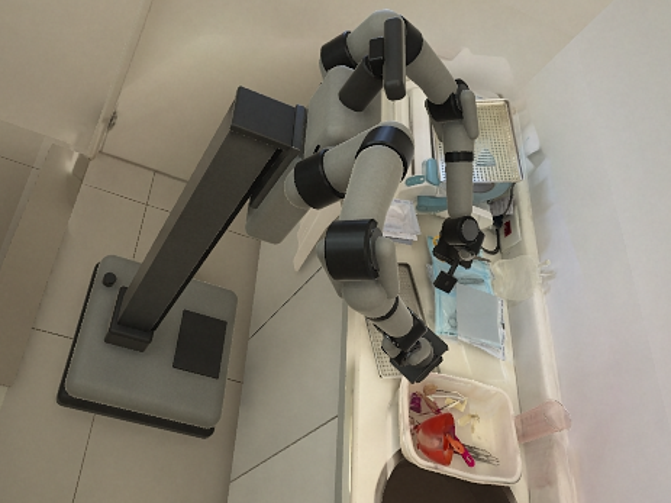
depth reading for the perforated metal tray @ <499, 100> ... 2.00 metres
range to the translucent bag @ <521, 280> ... 1.87 metres
depth order the red bowl @ <435, 451> vs the sterilization pouch @ <486, 334> - farther ... the sterilization pouch
the transparent pink container @ <536, 421> depth estimate ... 1.59 metres
